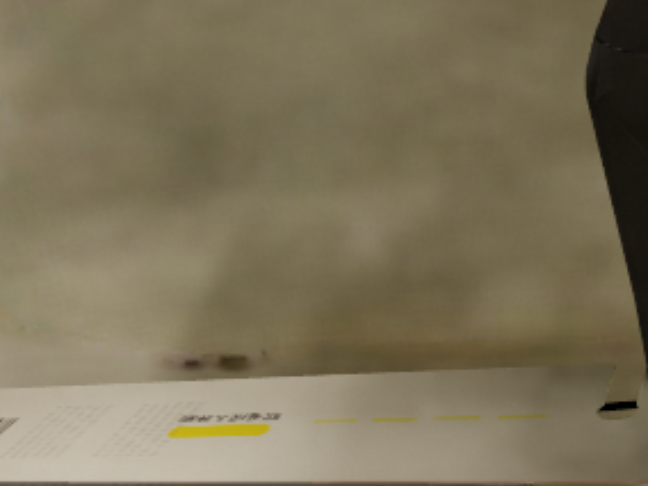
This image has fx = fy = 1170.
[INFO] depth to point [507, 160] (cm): 37.3
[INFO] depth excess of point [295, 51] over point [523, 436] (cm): 10.7
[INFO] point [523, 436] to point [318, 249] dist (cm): 13.8
